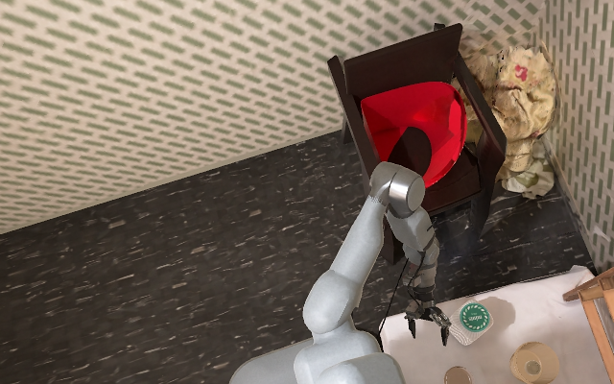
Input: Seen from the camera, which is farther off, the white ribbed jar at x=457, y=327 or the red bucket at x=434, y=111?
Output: red bucket
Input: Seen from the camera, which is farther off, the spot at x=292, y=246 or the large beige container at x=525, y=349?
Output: spot at x=292, y=246
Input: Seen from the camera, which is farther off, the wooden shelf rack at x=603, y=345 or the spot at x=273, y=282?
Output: spot at x=273, y=282
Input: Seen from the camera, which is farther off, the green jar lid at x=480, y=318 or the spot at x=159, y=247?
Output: spot at x=159, y=247
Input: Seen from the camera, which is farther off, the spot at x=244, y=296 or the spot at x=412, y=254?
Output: spot at x=244, y=296
